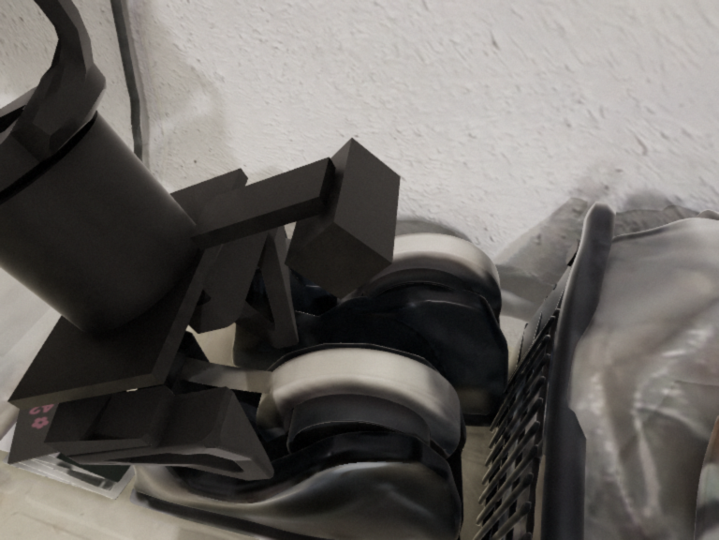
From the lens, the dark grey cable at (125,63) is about 343 mm away.
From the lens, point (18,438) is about 312 mm away.
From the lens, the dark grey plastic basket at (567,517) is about 189 mm away.
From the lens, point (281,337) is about 285 mm away.
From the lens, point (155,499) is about 315 mm away.
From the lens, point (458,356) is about 335 mm away.
